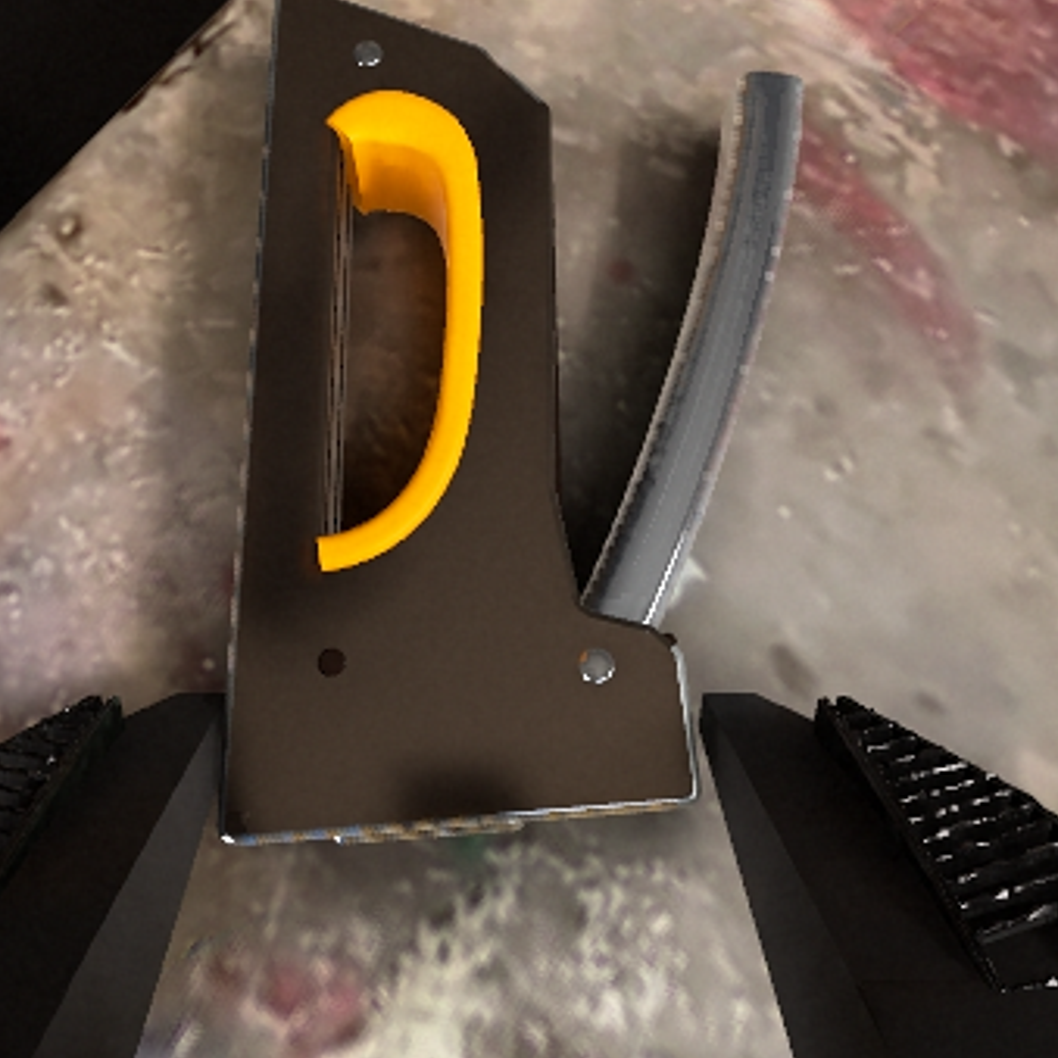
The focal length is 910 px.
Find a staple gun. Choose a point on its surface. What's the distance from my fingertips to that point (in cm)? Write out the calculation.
Where the fingertips would meet: at (467, 644), depth ≈ 17.9 cm
Staple gun: at (435, 607), depth ≈ 15.4 cm
Ahead = object depth - fingertip depth = 15.4 - 17.9 = -2.5 cm
Right of the fingertips ≈ -0.5 cm
Down from the fingertips ≈ -0.9 cm
Distance = sqrt(ahead^2 + right^2 + down^2) = sqrt((-2.5)^2 + (-0.5)^2 + (-0.9)^2) = 2.7 cm
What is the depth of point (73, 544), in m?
0.180
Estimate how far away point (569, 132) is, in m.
0.206
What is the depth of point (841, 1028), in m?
0.099
